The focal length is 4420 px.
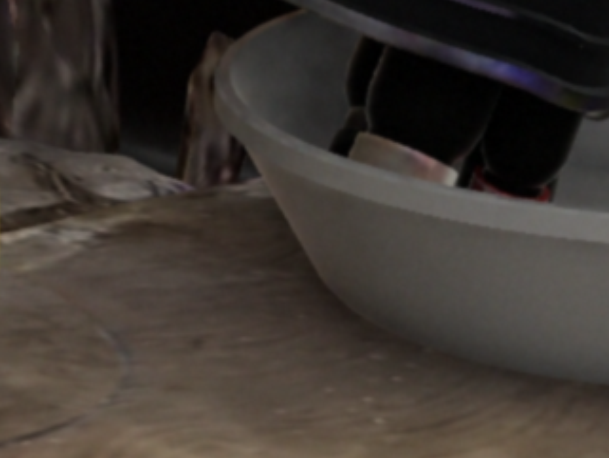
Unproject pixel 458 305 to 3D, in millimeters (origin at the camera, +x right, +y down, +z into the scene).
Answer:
(38, 19, 1087)

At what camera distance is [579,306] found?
1.07m

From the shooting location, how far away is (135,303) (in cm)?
113.7

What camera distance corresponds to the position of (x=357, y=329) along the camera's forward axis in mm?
1123

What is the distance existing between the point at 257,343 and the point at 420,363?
0.04m

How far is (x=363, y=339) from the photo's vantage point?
3.662 ft

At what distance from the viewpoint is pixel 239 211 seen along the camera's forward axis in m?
1.22

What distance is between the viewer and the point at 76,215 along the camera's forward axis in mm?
1209

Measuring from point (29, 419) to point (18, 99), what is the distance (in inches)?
9.57

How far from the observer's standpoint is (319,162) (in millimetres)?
1083

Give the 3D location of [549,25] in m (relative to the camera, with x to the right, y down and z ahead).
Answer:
(0.061, -0.051, 1.107)

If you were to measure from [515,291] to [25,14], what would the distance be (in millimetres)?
245

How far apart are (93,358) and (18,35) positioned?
0.20m

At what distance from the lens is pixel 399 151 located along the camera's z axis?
112.8 centimetres

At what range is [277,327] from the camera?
1122mm

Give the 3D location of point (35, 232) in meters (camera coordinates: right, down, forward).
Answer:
(-0.073, 0.001, 1.192)

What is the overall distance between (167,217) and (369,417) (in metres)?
0.17

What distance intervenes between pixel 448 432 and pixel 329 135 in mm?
175
